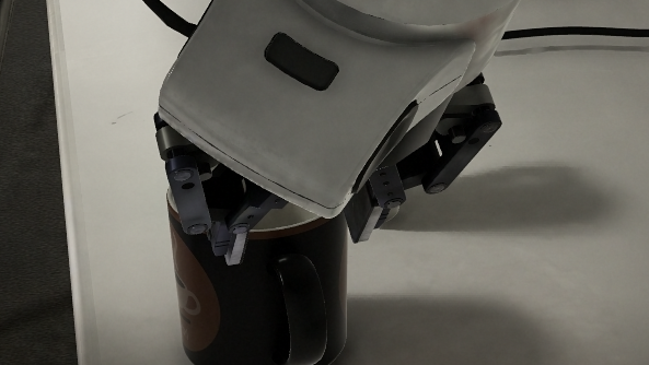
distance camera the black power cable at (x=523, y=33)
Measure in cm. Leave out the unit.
105.7
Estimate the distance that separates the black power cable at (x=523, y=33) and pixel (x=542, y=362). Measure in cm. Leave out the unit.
44.5
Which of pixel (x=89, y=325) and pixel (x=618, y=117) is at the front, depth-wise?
pixel (x=89, y=325)
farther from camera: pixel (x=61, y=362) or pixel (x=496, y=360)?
pixel (x=61, y=362)
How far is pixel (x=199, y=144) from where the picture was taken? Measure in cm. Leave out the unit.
38.4
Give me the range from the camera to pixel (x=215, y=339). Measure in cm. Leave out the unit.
64.8
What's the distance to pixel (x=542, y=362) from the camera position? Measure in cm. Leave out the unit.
67.0
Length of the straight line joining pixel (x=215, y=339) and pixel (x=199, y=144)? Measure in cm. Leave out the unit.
28.0
